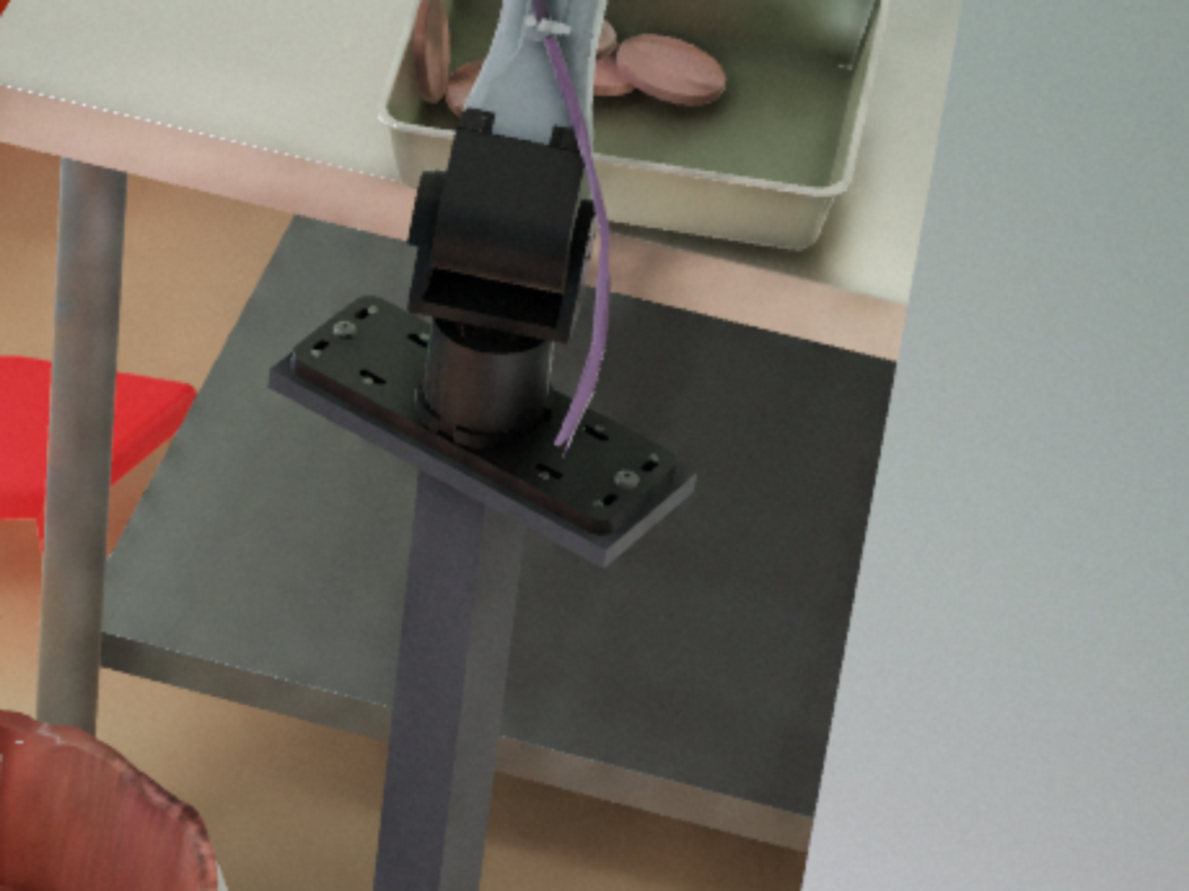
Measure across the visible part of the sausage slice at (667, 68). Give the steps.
Physical size ≈ 6.1 cm
Edge pixels: (619, 49), (722, 90)
Size in pixels = √((722 − 619)² + (90 − 49)²) = 111 px
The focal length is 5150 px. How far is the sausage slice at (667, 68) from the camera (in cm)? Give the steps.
Distance from the camera = focal length × physical size / size in pixels = 5150 × 6.1 / 111 = 283.0 cm
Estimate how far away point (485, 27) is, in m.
2.88
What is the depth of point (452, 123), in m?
2.81
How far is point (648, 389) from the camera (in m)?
3.44
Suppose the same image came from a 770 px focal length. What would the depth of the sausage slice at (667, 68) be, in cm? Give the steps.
Distance from the camera = focal length × physical size / size in pixels = 770 × 6.1 / 111 = 42.3 cm
